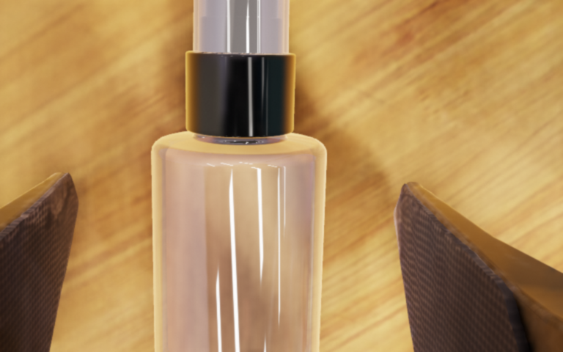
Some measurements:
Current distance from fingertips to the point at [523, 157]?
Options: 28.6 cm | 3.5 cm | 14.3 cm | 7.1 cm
7.1 cm

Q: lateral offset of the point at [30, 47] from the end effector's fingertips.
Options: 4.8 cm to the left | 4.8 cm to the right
4.8 cm to the left

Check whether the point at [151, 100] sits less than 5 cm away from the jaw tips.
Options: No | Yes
Yes

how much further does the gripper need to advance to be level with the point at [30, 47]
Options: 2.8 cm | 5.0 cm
2.8 cm

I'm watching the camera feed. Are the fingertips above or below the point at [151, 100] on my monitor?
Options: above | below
below

